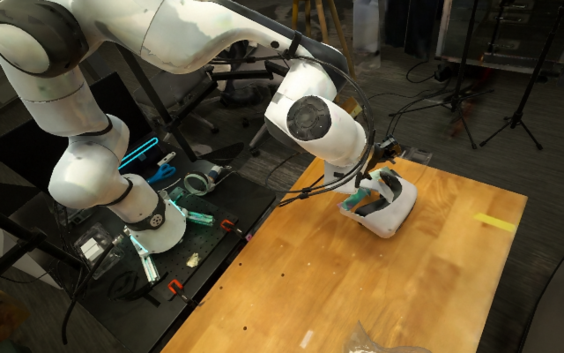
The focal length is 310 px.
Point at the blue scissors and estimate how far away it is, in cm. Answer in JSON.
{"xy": [160, 172], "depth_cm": 120.8}
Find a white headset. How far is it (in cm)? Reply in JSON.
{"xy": [393, 206], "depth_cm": 79.1}
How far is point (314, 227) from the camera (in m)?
0.908
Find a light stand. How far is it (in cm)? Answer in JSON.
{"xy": [546, 48], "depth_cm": 141.9}
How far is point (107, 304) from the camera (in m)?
0.894
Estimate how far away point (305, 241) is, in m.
0.884
